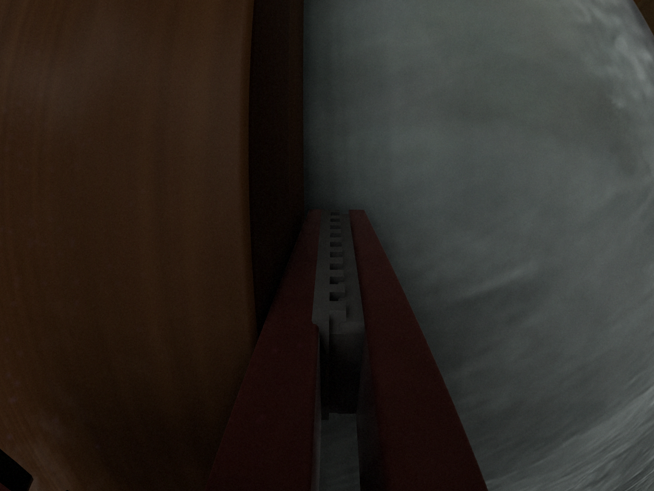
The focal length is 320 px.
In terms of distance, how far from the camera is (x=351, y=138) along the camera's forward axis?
8.0cm

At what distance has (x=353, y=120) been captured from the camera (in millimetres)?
79

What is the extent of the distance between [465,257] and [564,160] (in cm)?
4.5

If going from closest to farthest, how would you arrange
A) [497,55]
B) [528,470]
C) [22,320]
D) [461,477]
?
1. [461,477]
2. [22,320]
3. [497,55]
4. [528,470]

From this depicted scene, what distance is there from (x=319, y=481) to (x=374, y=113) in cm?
12.9

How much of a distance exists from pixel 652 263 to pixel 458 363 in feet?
0.30

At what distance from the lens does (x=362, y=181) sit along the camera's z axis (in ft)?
0.27

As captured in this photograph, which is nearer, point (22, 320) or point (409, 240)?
point (22, 320)

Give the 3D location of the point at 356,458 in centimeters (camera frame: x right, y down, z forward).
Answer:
(1.1, 7.6, 9.6)

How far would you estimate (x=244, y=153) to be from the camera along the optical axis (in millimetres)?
33

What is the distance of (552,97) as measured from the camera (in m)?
0.07

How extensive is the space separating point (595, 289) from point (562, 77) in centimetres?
7.1

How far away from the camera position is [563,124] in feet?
0.24

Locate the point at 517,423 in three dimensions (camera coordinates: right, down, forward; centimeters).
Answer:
(7.0, 6.5, 8.9)

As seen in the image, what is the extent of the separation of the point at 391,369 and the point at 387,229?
57 millimetres

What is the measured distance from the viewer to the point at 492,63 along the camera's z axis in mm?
72

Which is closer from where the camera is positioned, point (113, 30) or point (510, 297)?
point (113, 30)

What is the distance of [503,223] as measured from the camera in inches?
3.14

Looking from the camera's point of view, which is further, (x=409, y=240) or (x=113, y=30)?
(x=409, y=240)

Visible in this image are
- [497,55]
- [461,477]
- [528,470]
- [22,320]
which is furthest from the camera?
[528,470]

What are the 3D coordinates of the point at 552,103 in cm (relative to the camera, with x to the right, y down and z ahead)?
(6.8, -4.3, 7.2)

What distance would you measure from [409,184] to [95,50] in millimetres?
75

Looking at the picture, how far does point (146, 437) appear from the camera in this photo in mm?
41
